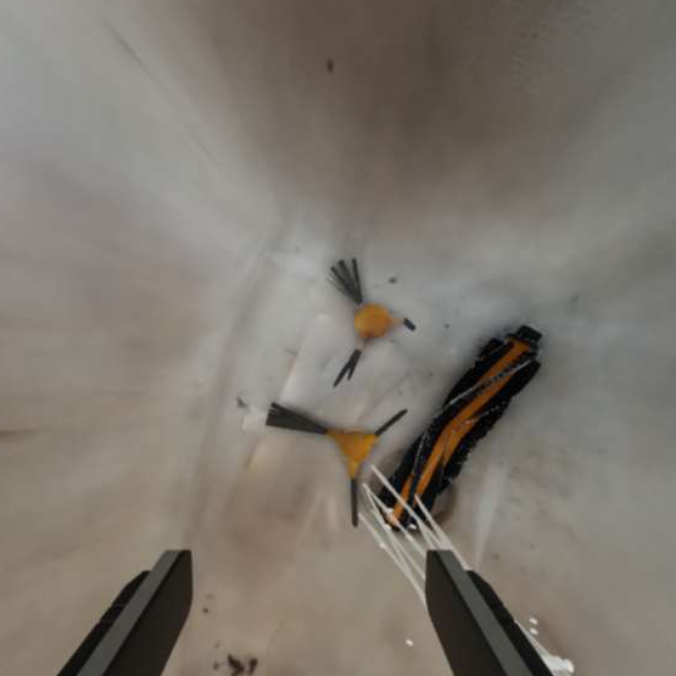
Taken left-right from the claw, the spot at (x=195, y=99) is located 52 mm to the left.
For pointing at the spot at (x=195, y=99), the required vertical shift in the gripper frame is up.
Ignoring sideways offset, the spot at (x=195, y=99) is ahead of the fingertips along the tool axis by 46 mm.
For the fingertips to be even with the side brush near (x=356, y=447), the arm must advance 130 mm.
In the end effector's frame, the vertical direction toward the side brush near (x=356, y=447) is down.
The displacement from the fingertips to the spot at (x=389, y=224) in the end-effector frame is 52 mm to the right, 153 mm up and 104 mm forward.
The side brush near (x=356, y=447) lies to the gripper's right.
